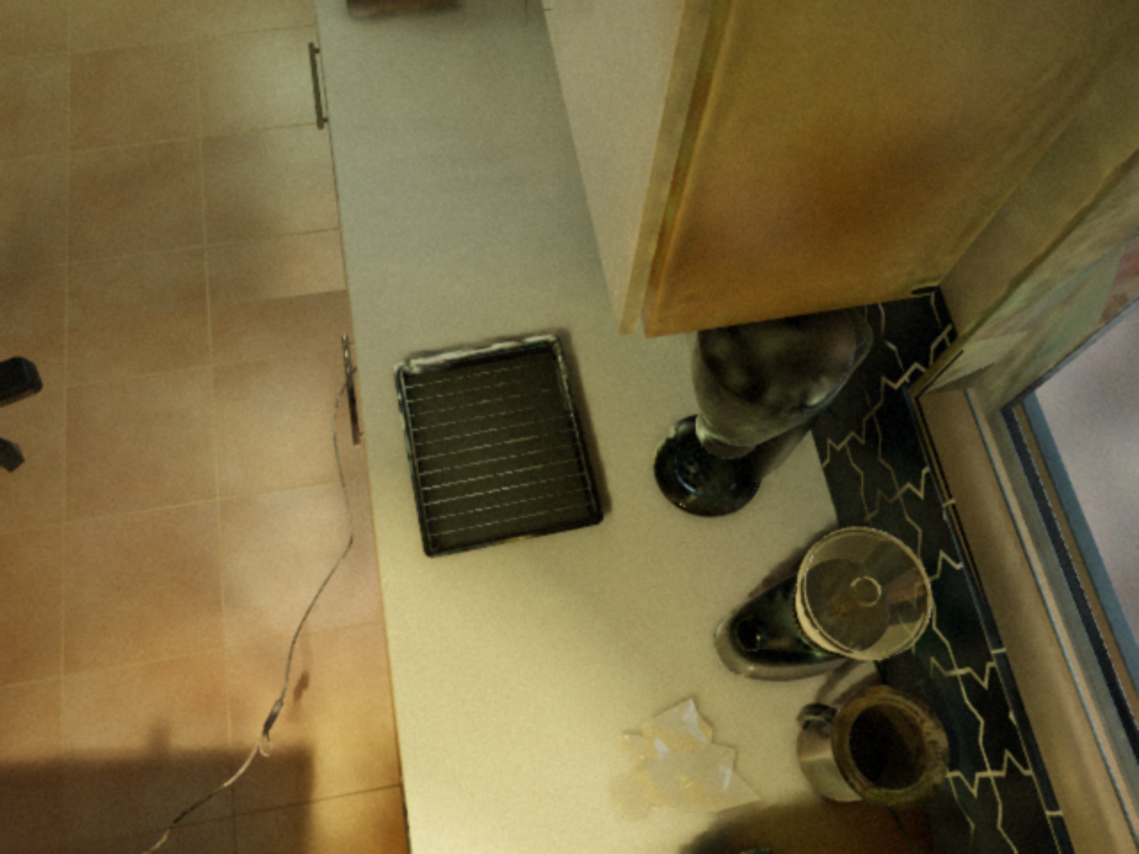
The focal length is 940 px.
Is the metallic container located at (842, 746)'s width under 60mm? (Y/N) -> N
